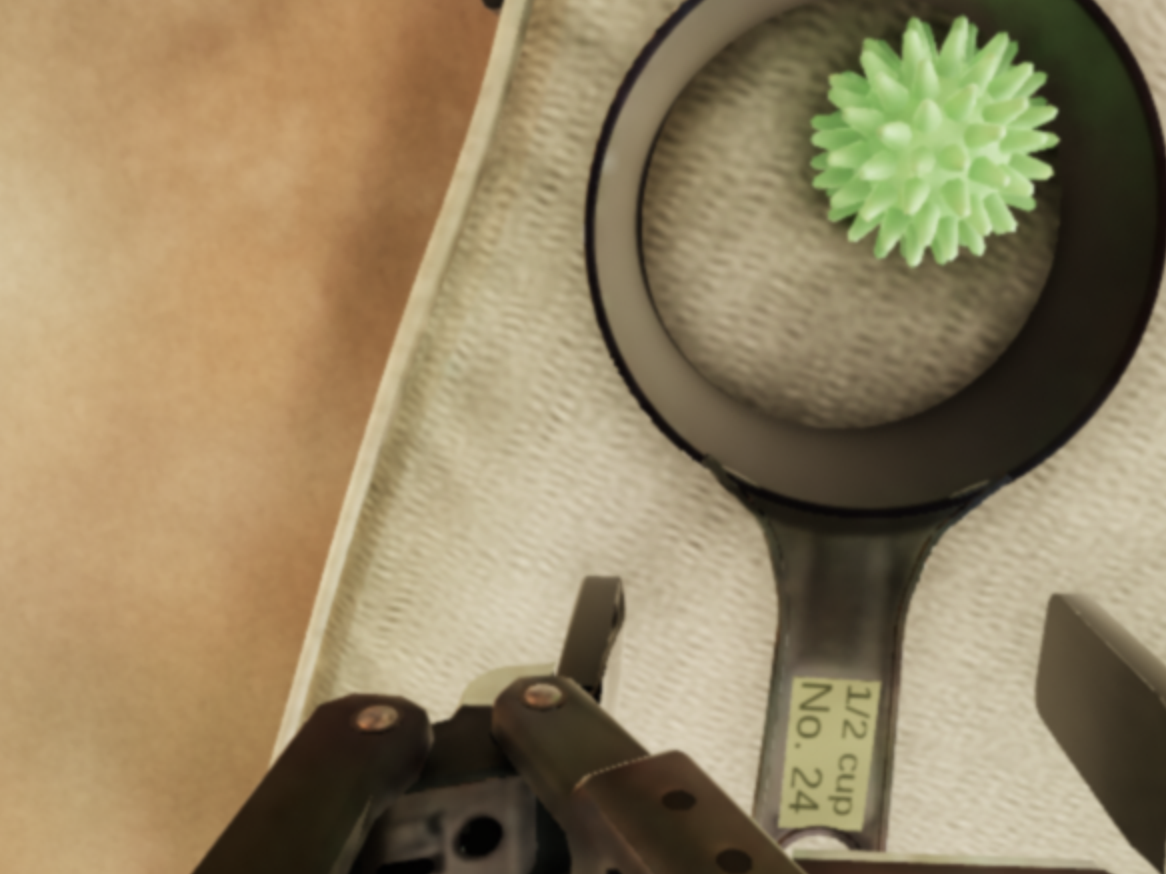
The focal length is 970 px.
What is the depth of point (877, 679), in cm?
16.2
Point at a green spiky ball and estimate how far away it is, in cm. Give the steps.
Location: (897, 165)
Edge pixels: (848, 233), (1015, 55)
Apparent size = √((1015 − 848)² + (233 − 55)²) = 244 px
Actual size ≈ 3.7 cm
Depth = focal length × actual size ÷ apparent size = 970 × 3.7 ÷ 244 = 14.7 cm
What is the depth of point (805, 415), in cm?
18.3
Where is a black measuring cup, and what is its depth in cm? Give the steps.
Location: (827, 485)
Edge pixels: (636, 402), (1106, 402)
Apparent size = 1106 − 636 = 470 px
Actual size ≈ 7.3 cm
Depth = focal length × actual size ÷ apparent size = 970 × 7.3 ÷ 470 = 15.1 cm
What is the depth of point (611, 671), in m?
0.133
